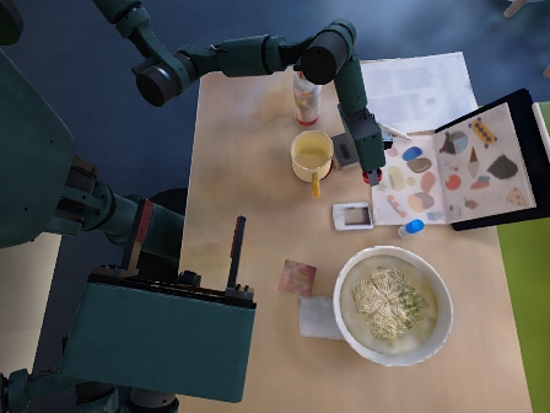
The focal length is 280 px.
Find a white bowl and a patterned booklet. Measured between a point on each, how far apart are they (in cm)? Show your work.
White bowl: at (405, 349), depth: about 49.9 cm
Patterned booklet: at (497, 181), depth: about 54.7 cm
Difference across the image: about 37.0 cm
Depth difference = 54.7 - 49.9 = 4.8 cm
Straight-line distance = sqrt(difference across the image^2 + depth difference^2) = sqrt(37.0^2 + 4.8^2) = 37.3 cm
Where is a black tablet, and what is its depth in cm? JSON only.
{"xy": [549, 194], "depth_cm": 48.1}
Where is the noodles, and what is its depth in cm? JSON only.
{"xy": [371, 295], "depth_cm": 52.8}
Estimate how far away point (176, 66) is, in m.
0.490
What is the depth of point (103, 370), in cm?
22.6
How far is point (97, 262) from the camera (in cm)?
151.0
